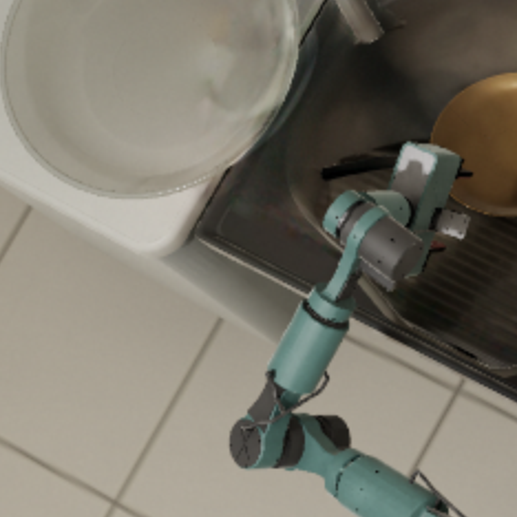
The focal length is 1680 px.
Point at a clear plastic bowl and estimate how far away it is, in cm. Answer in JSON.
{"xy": [175, 47], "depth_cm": 231.1}
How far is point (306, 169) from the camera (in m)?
2.294
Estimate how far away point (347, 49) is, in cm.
226.8
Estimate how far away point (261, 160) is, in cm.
223.7
